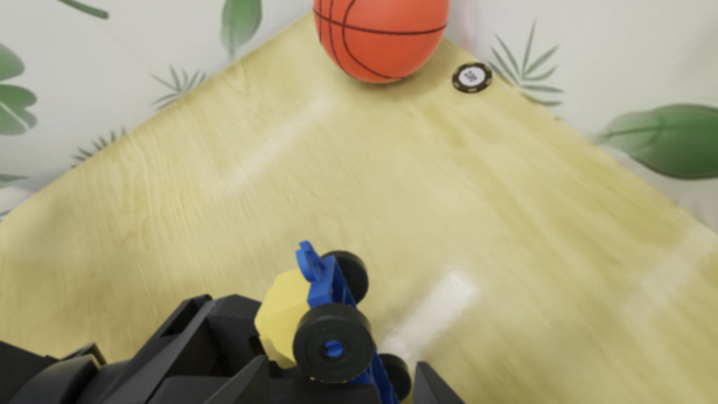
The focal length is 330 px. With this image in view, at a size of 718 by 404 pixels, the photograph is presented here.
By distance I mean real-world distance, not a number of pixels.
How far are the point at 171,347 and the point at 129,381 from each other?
0.80 inches

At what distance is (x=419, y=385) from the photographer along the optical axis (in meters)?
0.095

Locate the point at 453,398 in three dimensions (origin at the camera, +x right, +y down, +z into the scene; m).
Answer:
(0.023, 0.047, 0.078)

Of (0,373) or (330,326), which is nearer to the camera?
(330,326)

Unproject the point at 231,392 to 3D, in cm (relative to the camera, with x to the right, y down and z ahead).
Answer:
(-3.0, 4.4, 7.5)

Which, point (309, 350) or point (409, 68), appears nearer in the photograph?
point (309, 350)

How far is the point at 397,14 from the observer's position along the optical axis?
265mm

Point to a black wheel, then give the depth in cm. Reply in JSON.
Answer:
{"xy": [314, 335], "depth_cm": 10.7}

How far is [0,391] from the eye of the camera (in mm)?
150

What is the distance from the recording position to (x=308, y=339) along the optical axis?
0.352 feet

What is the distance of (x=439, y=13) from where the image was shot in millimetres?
283

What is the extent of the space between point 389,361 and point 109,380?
12.5 cm

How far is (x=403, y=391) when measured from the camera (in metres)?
0.170

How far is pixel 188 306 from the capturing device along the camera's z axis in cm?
17.8

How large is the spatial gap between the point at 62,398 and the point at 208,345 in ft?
0.178

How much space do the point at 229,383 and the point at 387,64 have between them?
28.2cm

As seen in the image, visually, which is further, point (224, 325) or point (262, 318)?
point (224, 325)

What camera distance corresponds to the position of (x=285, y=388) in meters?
0.119
